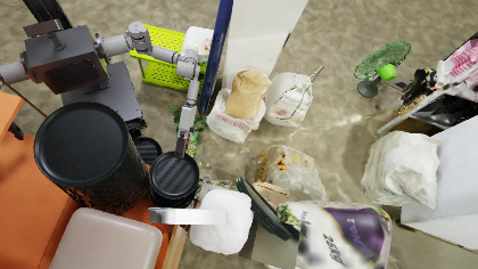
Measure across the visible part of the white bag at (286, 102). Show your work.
True size ≈ 44.0 cm
Endpoints: (283, 125), (292, 73)
Apparent size = √((292 - 283)² + (125 - 73)²) = 53 px
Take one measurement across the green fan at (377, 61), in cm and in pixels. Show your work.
True size ≈ 30.0 cm
Endpoints: (369, 53), (393, 77)
Apparent size = √((393 - 369)² + (77 - 53)²) = 34 px
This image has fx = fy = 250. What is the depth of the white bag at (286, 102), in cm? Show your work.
Distance from the camera = focal length × true size / apparent size = 250 × 44.0 / 53 = 207.5 cm
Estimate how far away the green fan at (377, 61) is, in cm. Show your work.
Distance from the camera = focal length × true size / apparent size = 250 × 30.0 / 34 = 220.6 cm
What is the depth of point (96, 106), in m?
1.125
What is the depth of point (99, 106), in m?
1.123
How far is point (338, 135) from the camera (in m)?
2.317
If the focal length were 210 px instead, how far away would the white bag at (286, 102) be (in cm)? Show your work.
Distance from the camera = focal length × true size / apparent size = 210 × 44.0 / 53 = 174.3 cm
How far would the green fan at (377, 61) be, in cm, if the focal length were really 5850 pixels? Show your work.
Distance from the camera = focal length × true size / apparent size = 5850 × 30.0 / 34 = 5161.8 cm
